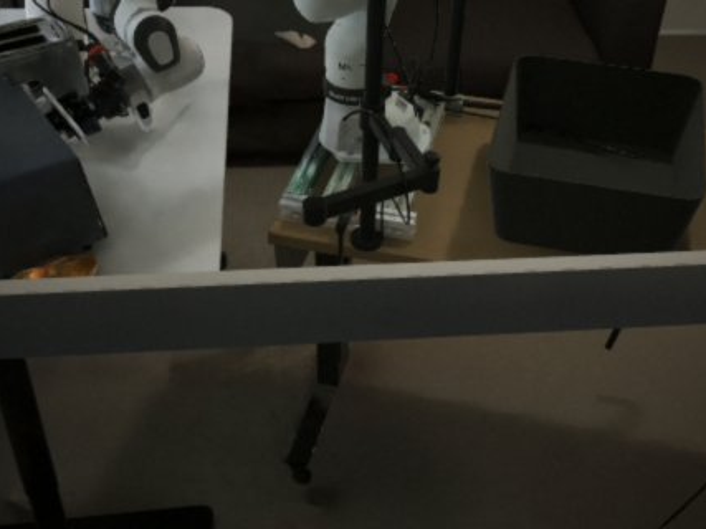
point (577, 333) observed depth: 2.74m.
viewer distance to point (391, 225): 1.84m.
point (586, 121) depth value: 2.10m.
point (43, 415) depth from viewpoint: 2.49m.
estimated depth of point (458, 468): 2.38m.
